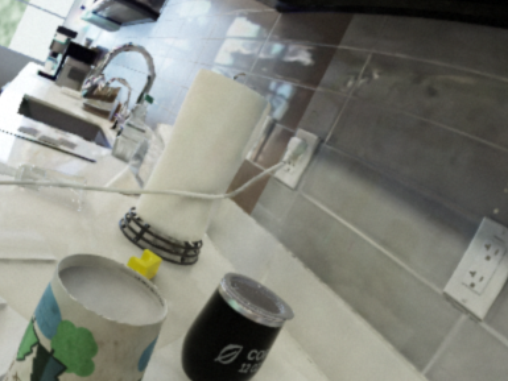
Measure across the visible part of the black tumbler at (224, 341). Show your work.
Actual size ~ 8.5 cm
Edge pixels: (192, 320), (261, 365)
Size in pixels = sqrt((261 - 192)**2 + (365 - 320)**2) = 82 px
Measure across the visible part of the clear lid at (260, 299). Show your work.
Actual size ~ 8.1 cm
Edge pixels: (223, 277), (292, 318)
Size in pixels = sqrt((292 - 223)**2 + (318 - 277)**2) = 80 px
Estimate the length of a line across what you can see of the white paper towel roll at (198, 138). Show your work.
Actual size ~ 13.9 cm
Edge pixels: (172, 126), (243, 160)
Size in pixels = sqrt((243 - 172)**2 + (160 - 126)**2) = 79 px
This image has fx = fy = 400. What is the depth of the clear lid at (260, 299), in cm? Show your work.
Distance from the camera = focal length * actual size / size in pixels = 400 * 8.1 / 80 = 40.5 cm
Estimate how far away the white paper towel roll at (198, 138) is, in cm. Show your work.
Distance from the camera = focal length * actual size / size in pixels = 400 * 13.9 / 79 = 70.4 cm
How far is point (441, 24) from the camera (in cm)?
54.3
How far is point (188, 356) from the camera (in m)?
0.392
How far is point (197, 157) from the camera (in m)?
0.650
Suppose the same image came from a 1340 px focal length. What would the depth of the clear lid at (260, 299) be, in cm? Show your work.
Distance from the camera = focal length * actual size / size in pixels = 1340 * 8.1 / 80 = 135.7 cm
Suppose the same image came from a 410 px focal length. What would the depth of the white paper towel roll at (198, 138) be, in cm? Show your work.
Distance from the camera = focal length * actual size / size in pixels = 410 * 13.9 / 79 = 72.1 cm
